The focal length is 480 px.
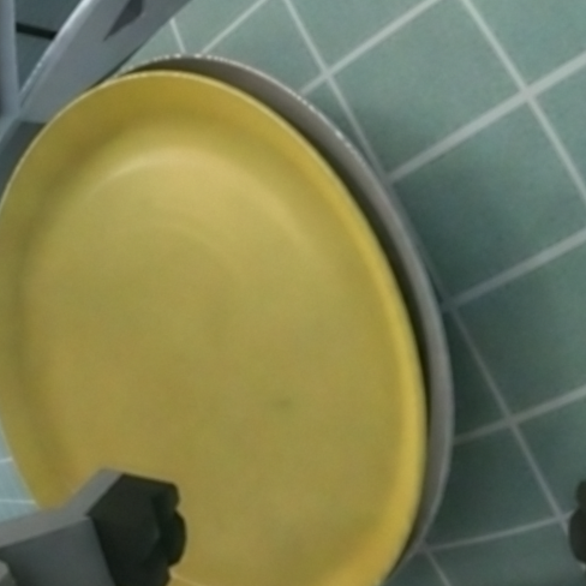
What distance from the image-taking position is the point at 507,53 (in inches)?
4.24

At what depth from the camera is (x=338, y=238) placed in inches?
4.80

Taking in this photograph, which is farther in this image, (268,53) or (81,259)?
(81,259)

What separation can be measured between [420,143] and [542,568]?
149 mm

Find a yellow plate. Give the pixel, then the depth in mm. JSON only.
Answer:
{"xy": [282, 410], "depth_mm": 136}

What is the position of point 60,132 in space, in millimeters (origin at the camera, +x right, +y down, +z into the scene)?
(-88, -54, 157)

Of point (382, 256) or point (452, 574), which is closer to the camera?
point (382, 256)

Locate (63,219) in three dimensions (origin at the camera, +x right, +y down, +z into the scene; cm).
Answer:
(-9.4, -2.5, 18.0)

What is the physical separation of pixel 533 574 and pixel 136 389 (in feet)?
0.497

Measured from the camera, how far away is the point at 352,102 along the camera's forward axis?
0.136 metres

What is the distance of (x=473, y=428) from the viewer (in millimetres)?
136

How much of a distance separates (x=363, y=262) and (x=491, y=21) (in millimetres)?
76

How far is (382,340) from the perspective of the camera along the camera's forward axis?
0.118 m

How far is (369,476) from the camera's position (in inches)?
4.89

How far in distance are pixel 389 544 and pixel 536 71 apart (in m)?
0.127

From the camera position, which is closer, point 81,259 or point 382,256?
point 382,256

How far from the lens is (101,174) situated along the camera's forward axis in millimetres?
167

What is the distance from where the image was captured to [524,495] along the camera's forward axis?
132mm
